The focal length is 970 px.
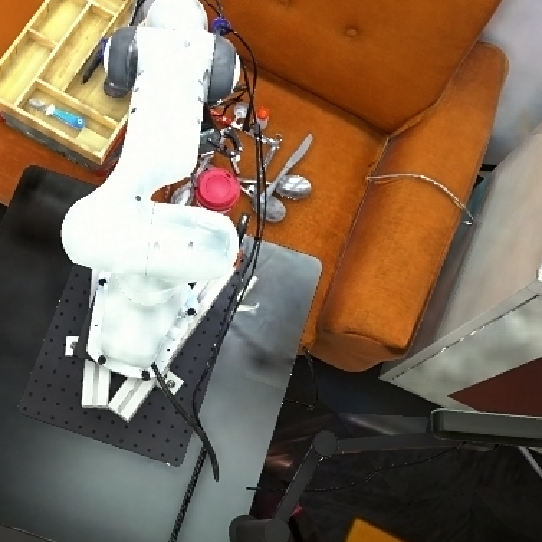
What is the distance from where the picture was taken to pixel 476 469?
2.55 meters

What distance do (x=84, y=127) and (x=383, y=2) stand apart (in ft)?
2.28

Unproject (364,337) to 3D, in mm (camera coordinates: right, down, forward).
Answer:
(192, 135, 2020)

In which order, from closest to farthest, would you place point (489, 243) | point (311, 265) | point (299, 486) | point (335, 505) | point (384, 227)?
point (299, 486) → point (311, 265) → point (489, 243) → point (384, 227) → point (335, 505)

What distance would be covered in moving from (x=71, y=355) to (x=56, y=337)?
0.04 meters

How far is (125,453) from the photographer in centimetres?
171.9

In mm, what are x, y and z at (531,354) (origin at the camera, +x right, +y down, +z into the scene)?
(492, 156, 1869)

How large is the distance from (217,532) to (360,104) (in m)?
1.05

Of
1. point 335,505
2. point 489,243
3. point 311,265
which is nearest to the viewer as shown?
point 311,265

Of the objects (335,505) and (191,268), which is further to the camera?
(335,505)

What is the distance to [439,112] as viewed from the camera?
2192mm

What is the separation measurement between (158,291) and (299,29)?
35.66 inches

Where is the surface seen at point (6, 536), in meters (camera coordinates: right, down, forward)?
(-0.426, 0.427, 1.575)

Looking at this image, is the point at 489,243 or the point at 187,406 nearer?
the point at 187,406

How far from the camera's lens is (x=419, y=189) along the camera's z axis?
210.7cm

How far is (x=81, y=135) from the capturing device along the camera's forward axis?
2.04 metres

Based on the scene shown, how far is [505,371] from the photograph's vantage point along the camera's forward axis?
203.5 cm

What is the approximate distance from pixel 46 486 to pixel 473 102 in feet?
4.04

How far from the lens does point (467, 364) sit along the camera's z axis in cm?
210.5

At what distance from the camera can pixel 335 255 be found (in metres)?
2.19

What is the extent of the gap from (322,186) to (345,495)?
804mm

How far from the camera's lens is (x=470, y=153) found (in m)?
2.14

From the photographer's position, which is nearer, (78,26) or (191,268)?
(191,268)
